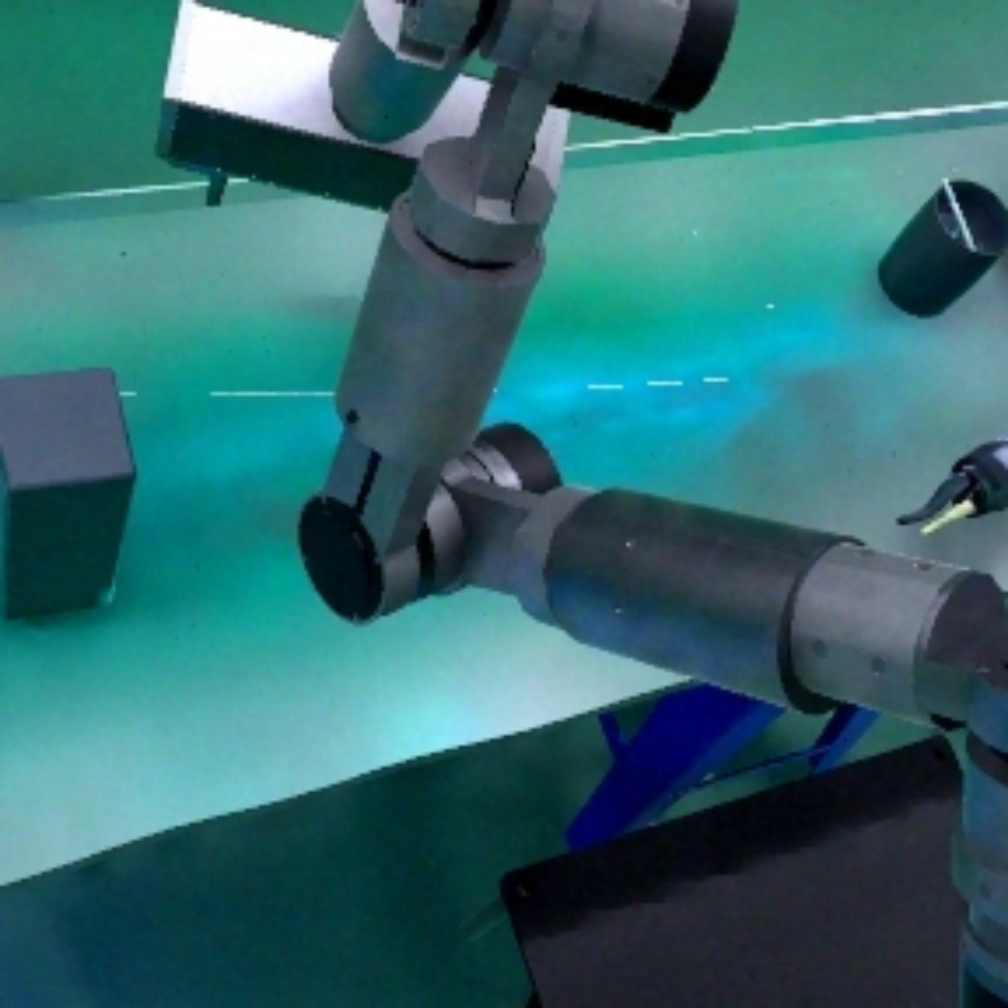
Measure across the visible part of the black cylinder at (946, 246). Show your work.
True size ≈ 11.0 cm
Edge pixels: (892, 301), (997, 196)
Size in pixels = √((997 - 892)² + (301 - 196)²) = 148 px
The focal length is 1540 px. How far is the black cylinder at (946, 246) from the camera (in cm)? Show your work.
Distance from the camera = focal length · true size / size in pixels = 1540 · 11.0 / 148 = 114.5 cm
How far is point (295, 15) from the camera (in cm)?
115.7
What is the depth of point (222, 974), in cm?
155.0
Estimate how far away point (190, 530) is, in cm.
93.9
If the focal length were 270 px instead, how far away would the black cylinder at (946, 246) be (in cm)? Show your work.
Distance from the camera = focal length · true size / size in pixels = 270 · 11.0 / 148 = 20.1 cm
